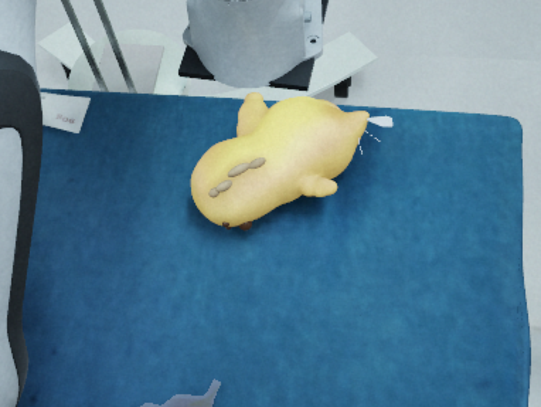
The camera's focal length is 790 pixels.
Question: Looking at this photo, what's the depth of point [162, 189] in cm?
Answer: 94.4 cm

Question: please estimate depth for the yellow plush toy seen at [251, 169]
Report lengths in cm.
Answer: 84.3 cm

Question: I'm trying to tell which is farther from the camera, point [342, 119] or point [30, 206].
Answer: Point [342, 119]

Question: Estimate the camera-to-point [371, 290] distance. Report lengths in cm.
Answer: 86.0 cm

